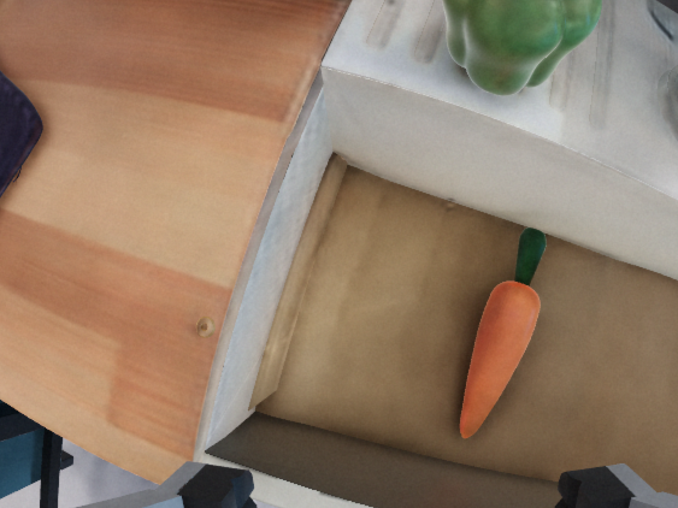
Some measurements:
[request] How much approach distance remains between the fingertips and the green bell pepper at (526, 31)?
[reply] approx. 18 mm
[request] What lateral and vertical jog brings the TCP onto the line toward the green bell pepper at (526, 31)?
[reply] 32 mm to the right / 114 mm up
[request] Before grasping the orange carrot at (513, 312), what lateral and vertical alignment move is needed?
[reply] 55 mm to the right / 27 mm up
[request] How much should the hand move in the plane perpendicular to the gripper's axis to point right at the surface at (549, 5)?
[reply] 38 mm to the right / 121 mm up
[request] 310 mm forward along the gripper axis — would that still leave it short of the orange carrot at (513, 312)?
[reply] no
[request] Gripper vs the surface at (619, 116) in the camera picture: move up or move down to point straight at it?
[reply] up
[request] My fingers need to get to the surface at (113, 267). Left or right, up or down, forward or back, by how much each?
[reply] 102 mm to the left / 51 mm up / 44 mm forward
